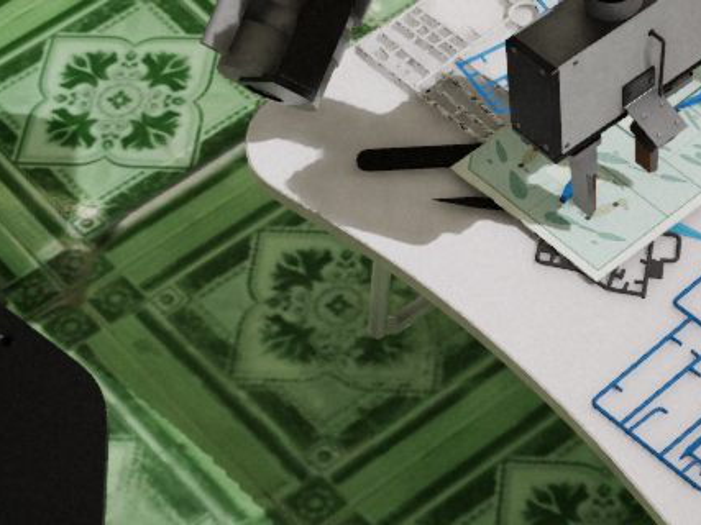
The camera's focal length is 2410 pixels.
the black flat strip @ x=366, y=158 depth (from camera):
1.71 m
lens-to-dark grey runner @ x=654, y=264 distance:
1.63 m
the point at x=627, y=0 depth from viewpoint:
1.49 m
farther from camera (the point at x=670, y=443 vs the point at x=375, y=283):
the point at x=375, y=283
d(the dark grey runner @ x=654, y=264, the black tweezers @ x=468, y=200):
0.14 m
the black tweezers @ x=468, y=200 z-depth:
1.68 m
estimated 3D distance, the point at x=504, y=255 to the black flat strip @ x=366, y=158:
0.13 m
real distance the point at x=621, y=138 to the point at x=375, y=283:
0.28 m
